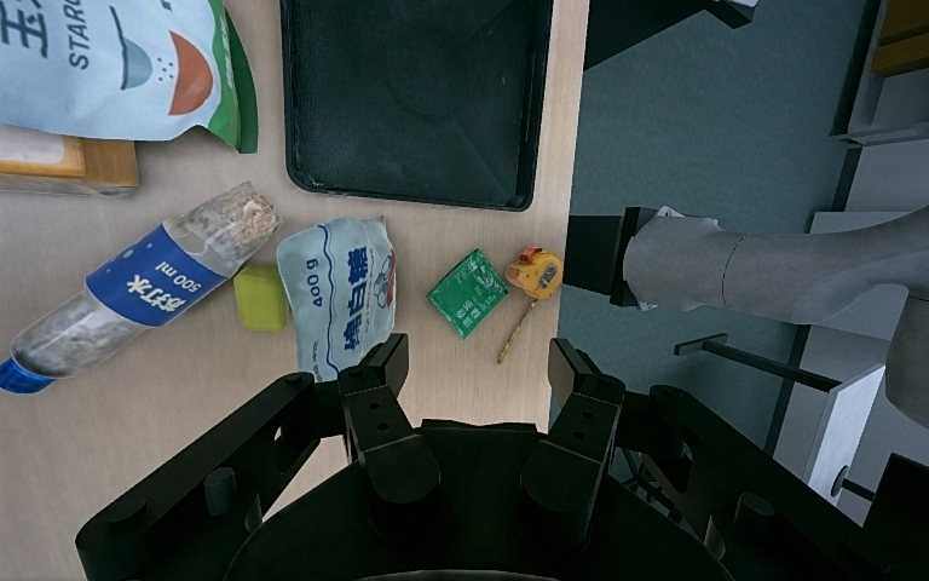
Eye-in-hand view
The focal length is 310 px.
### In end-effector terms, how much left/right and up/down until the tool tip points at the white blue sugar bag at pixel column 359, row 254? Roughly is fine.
left by 4 inches; up by 1 inch

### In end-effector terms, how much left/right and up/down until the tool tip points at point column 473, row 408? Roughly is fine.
left by 0 inches; down by 9 inches

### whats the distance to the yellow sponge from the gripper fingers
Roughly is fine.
8 inches

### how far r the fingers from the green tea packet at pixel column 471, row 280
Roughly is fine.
11 inches

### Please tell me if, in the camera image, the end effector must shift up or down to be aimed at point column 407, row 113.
up

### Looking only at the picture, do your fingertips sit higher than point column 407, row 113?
no

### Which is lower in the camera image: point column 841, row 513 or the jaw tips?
point column 841, row 513

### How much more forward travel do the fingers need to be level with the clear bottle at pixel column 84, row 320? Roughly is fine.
3 inches

